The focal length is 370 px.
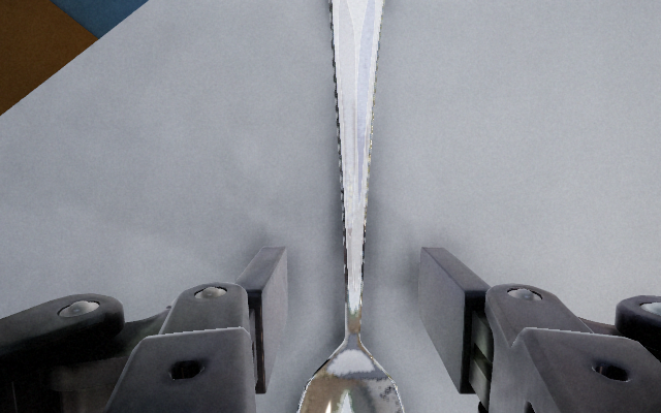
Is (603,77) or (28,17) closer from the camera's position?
(603,77)

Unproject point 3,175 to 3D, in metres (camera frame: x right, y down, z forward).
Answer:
(-0.099, -0.010, 0.112)

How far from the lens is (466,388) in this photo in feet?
0.24

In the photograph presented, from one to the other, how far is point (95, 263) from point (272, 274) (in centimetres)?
6.9

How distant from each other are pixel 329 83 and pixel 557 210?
0.260ft

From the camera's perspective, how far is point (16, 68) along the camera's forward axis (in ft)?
2.30

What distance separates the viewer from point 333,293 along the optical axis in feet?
0.39

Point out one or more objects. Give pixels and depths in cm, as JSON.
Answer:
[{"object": "silver spoon", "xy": [339, 391], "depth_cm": 12.2}]

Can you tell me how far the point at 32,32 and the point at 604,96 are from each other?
0.91 m

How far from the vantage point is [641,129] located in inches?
4.34

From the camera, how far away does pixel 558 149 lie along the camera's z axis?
111 mm

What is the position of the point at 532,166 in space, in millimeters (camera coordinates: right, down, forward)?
(61, -12, 112)

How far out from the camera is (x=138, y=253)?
116 mm

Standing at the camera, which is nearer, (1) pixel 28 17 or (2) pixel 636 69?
(2) pixel 636 69

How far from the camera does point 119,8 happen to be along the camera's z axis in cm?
27.9

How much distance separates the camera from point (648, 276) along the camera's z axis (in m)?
0.12

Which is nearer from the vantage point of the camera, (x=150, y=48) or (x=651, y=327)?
(x=651, y=327)

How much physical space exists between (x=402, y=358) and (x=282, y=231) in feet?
0.19
